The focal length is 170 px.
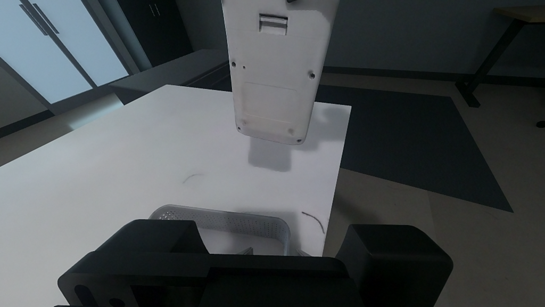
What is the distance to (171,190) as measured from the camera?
12.80 inches

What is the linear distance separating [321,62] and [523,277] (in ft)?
4.617

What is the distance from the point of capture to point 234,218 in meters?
0.222

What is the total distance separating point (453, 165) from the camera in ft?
3.997

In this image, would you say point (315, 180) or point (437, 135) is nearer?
point (315, 180)

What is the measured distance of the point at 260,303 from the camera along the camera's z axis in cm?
3.0

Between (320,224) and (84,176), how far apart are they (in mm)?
509

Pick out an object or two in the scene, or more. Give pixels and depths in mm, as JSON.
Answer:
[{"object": "calculator", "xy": [283, 49], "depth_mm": 137}]

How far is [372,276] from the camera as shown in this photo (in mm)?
40

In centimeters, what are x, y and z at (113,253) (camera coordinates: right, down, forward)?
(-3.5, 2.2, 3.7)

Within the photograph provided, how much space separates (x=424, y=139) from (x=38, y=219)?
2.073 m

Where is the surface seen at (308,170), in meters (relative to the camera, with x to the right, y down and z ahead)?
(0.072, 0.034, 0.332)

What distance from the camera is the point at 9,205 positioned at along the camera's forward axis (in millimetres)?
331

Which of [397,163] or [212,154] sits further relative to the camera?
[397,163]

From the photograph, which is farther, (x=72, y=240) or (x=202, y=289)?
(x=72, y=240)

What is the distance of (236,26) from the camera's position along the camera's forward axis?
0.136 metres

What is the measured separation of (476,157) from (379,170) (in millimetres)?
737

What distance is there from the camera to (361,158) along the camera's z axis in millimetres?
1339
